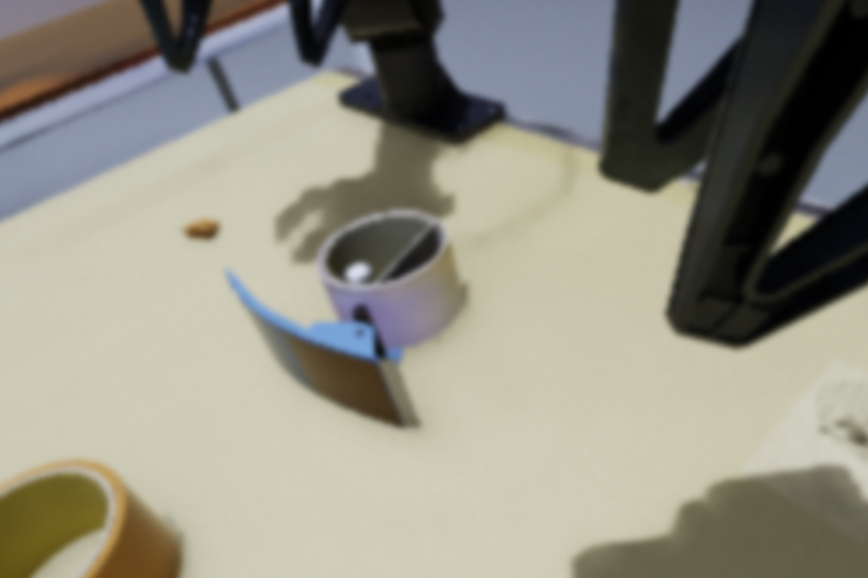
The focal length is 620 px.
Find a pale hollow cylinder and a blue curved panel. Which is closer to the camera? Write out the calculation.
Pale hollow cylinder: pixel (421, 320), depth ≈ 36.9 cm
Blue curved panel: pixel (358, 355), depth ≈ 30.2 cm
Comparison: 30.2 < 36.9
Answer: blue curved panel
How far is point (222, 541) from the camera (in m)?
0.304
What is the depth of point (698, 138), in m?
0.120
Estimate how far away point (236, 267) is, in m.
0.478
